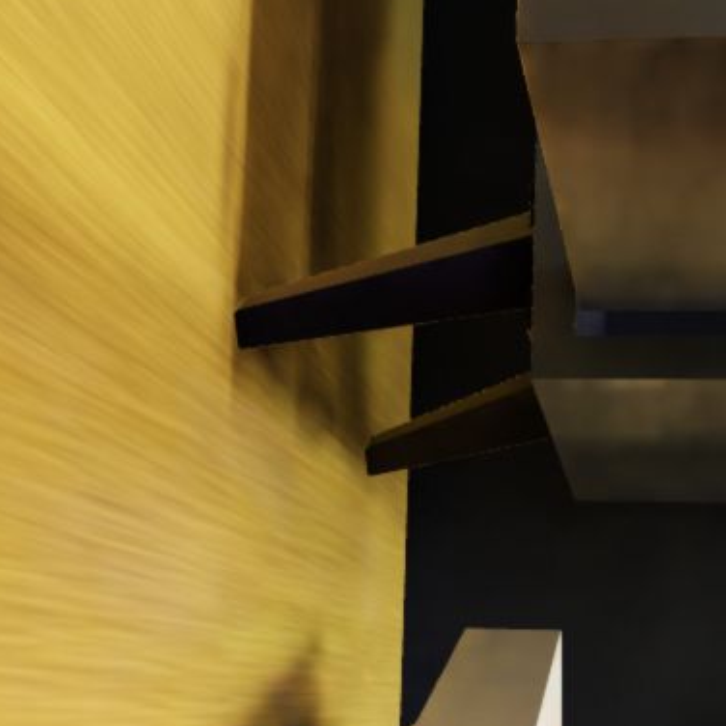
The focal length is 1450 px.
Determine whether pixel (499, 618) is positioned at a distance of less than 2 meters from the camera.
a) No
b) Yes
b
what depth is pixel (66, 342) at
a) 0.11 meters
b) 0.17 meters
c) 0.26 meters
d) 0.41 meters
d
Say the depth of pixel (620, 458).
a) 0.68 meters
b) 1.03 meters
a
Is pixel (323, 576) more remote from the camera than pixel (120, 703)?
a) Yes
b) No
a
